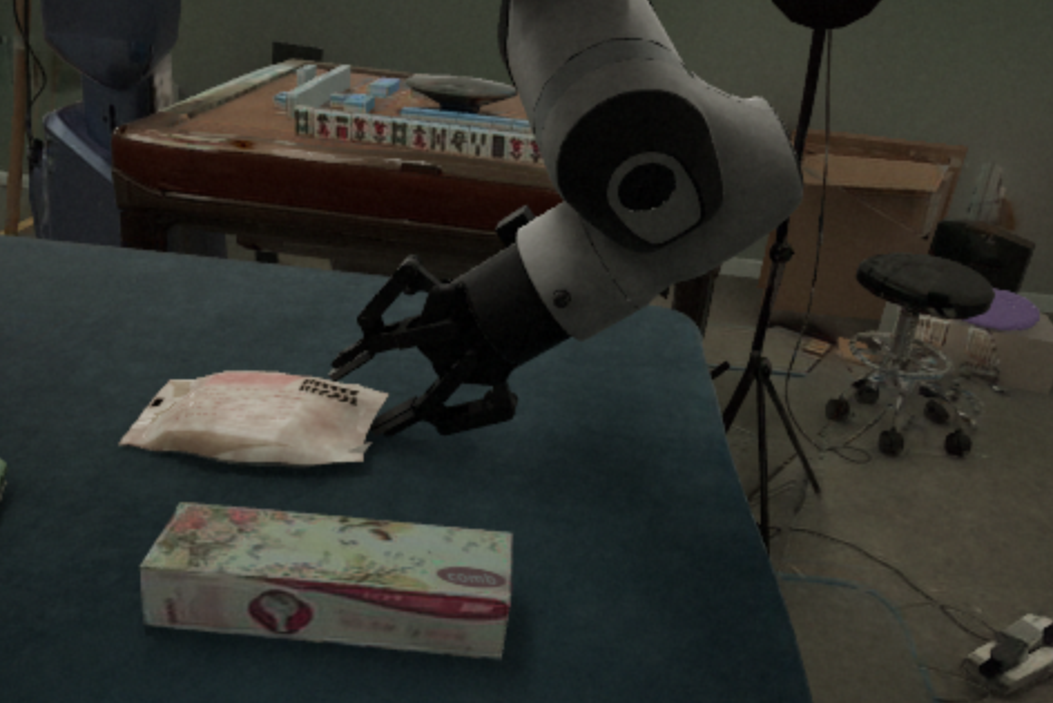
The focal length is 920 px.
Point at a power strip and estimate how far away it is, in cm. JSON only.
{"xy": [1002, 663], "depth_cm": 160.5}
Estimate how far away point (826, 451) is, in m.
2.348
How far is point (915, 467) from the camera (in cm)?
232.2
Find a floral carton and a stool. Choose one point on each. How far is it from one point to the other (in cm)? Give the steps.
Floral carton: pixel (398, 594), depth ≈ 47.5 cm
Stool: pixel (895, 275), depth ≈ 224.9 cm
Offset across the image ≈ 103.1 cm
Depth offset = 224.9 - 47.5 = 177.4 cm
Straight-line distance = √(offset across the image² + depth offset²) = √(103.1² + 177.4²) = 205.2 cm
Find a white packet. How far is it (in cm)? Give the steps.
Position in the image: (179, 418)
Opposite edges: (147, 407), (367, 429)
Size in pixels = √((367 - 147)² + (429 - 407)²) = 221 px
Real size ≈ 16.6 cm
Distance from the camera = focal length × real size / size in pixels = 920 × 16.6 / 221 = 69.1 cm
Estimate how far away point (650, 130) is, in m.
0.479
